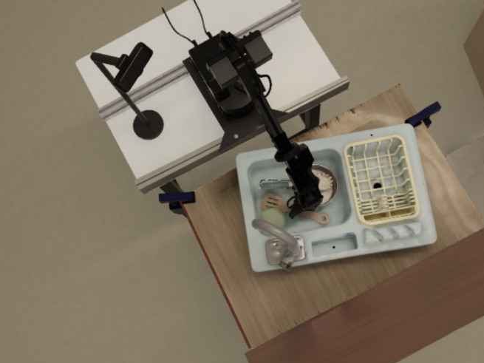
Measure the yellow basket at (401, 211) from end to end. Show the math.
Actual size ≈ 18.7 cm
Endpoints: (372, 138), (390, 222)
Size in the image = √((390 − 372)² + (222 − 138)²) = 86 px
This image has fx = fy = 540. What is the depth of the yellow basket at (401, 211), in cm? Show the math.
Depth = focal length × actual size ÷ size in the image = 540 × 18.7 ÷ 86 = 117.4 cm
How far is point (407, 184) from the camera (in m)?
1.174
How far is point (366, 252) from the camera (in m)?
1.128
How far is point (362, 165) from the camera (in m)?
1.220
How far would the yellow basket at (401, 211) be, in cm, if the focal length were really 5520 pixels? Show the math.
Depth = focal length × actual size ÷ size in the image = 5520 × 18.7 ÷ 86 = 1200.3 cm
